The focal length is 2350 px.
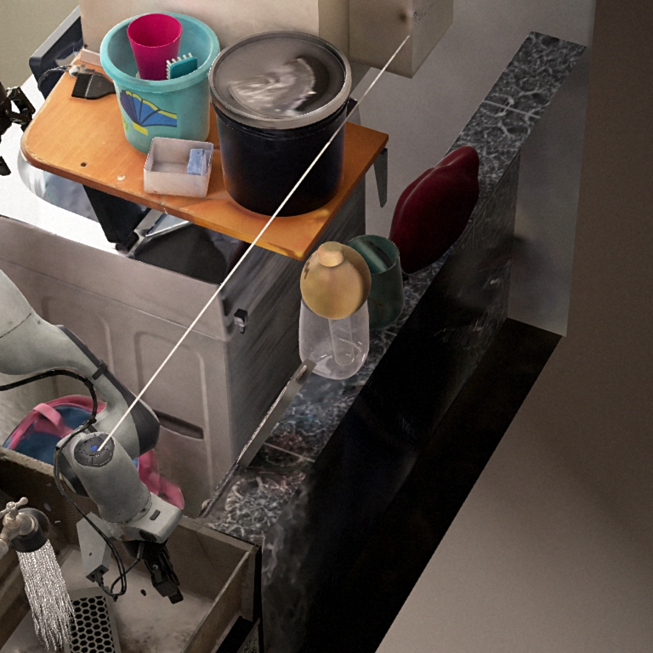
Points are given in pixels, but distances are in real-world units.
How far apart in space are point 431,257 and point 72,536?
86.8cm

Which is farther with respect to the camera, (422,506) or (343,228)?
(422,506)

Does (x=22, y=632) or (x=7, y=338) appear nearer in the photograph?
(x=7, y=338)

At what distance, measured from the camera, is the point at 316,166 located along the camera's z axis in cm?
375.1

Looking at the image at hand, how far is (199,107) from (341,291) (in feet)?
1.458

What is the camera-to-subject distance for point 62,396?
4749 mm

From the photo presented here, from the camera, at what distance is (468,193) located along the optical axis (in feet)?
14.784

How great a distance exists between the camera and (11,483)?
4.170 metres

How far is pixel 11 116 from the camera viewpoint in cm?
400.6

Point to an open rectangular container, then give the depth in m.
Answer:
[172,162], 3.898 m

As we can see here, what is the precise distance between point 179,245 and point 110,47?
21.55 inches

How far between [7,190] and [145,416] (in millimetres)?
859

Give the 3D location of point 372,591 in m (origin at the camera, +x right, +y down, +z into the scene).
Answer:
(0.099, 0.565, 5.009)

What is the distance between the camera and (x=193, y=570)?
4.079 m

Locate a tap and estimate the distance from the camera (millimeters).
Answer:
(35, 533), 3690 millimeters

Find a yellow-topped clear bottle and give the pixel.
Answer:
[354,275]

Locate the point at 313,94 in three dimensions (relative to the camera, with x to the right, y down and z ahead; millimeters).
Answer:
(-21, -366, 3709)

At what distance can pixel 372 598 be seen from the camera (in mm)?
4996

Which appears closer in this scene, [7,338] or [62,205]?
[7,338]

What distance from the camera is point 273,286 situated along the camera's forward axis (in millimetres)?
4489
